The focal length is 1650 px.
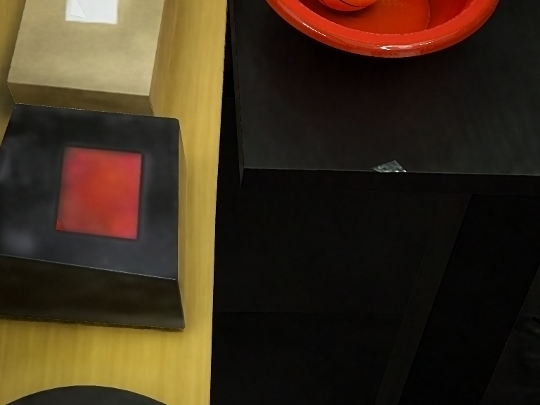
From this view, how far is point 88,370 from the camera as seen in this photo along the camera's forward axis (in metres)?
0.928

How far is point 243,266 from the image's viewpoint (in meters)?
1.927

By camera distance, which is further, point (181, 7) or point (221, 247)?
point (221, 247)

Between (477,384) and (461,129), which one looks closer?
(461,129)

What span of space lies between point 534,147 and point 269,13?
8.07 inches

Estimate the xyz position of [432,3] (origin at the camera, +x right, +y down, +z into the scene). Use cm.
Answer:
(11.4, -14.1, 116.4)

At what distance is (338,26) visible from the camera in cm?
107.3

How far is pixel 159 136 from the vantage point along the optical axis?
38.03 inches

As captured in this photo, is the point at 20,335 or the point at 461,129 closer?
the point at 20,335

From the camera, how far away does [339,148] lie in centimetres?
107.9

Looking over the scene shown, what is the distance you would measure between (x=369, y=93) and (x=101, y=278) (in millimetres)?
283

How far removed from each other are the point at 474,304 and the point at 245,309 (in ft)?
1.668

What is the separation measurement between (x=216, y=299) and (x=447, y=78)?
2.660ft

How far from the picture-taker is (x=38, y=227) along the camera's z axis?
91.0 centimetres

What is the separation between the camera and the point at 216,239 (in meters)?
1.946

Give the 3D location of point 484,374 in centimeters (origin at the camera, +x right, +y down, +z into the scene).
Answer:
(19.8, 15.9, 152.2)

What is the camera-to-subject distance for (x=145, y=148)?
0.958m

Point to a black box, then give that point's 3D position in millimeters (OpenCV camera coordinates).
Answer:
(97, 194), at (-97, -5, 931)
